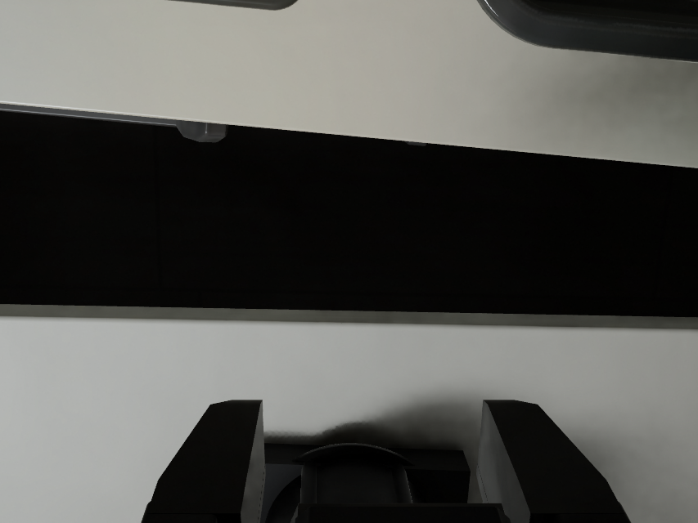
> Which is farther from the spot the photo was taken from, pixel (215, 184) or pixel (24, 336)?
Pixel (215, 184).
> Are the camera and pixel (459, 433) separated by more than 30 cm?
Yes.
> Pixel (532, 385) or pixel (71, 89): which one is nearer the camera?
Pixel (71, 89).
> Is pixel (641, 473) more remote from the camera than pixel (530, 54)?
Yes.
